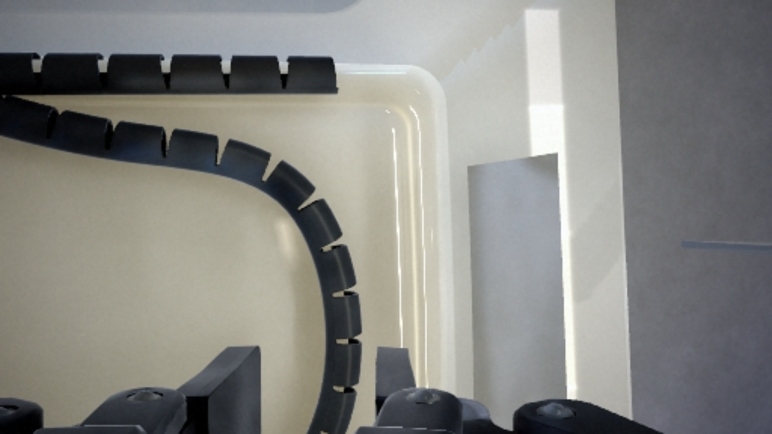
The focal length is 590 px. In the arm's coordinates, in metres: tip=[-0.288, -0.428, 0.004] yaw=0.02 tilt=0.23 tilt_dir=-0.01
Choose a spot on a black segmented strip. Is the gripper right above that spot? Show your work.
Black segmented strip: at (207, 70)
Where the gripper would land: (301, 346)
Offset right in the image ≈ -0.025 m
Offset up in the image ≈ 0.078 m
Image right, in the arm's axes = (cos(yaw), sin(yaw)) = (cos(0.02), sin(0.02)) = (1.000, 0.020)
Image up, in the arm's axes = (-sin(yaw), cos(yaw)) = (-0.020, 1.000)
Move = offset right × image right + offset up × image up = -0.025 × (1.000, 0.020) + 0.078 × (-0.020, 1.000) = (-0.027, 0.077) m
Target = tip + move = (-0.288, -0.428) + (-0.027, 0.077) = (-0.315, -0.351) m
Length of the move = √((-0.027)² + 0.077²) = 0.082 m
Lined up (within 0.02 m)? 0.082 ≥ 0.02, so no
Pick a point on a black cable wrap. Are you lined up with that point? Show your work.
Black cable wrap: at (254, 160)
Where the gripper would land: (301, 346)
Offset right in the image ≈ -0.014 m
Offset up in the image ≈ 0.053 m
Image right, in the arm's axes = (cos(yaw), sin(yaw)) = (cos(0.02), sin(0.02)) = (1.000, 0.020)
Image up, in the arm's axes = (-sin(yaw), cos(yaw)) = (-0.020, 1.000)
Move = offset right × image right + offset up × image up = -0.014 × (1.000, 0.020) + 0.053 × (-0.020, 1.000) = (-0.015, 0.053) m
Target = tip + move = (-0.288, -0.428) + (-0.015, 0.053) = (-0.303, -0.375) m
Length of the move = √((-0.015)² + 0.053²) = 0.055 m
Lined up (within 0.02 m)? 0.055 ≥ 0.02, so no
